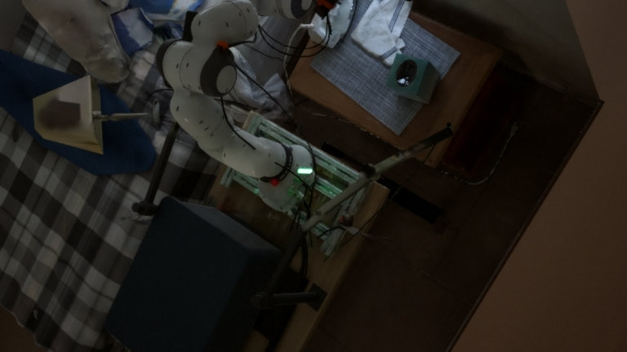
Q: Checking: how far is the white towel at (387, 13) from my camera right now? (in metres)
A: Around 2.23 metres.
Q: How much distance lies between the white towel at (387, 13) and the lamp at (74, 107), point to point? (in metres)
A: Best guess: 1.15 metres.
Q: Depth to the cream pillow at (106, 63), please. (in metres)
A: Its depth is about 2.62 metres.
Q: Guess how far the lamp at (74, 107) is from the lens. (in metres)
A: It's 2.32 metres away.
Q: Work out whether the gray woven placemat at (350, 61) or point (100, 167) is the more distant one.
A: Looks like point (100, 167).
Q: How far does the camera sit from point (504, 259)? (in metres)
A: Looks like 2.49 metres.
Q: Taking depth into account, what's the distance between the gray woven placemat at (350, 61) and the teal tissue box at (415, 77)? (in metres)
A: roughly 0.33 metres
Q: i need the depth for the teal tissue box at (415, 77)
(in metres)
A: Depth: 2.02 metres.
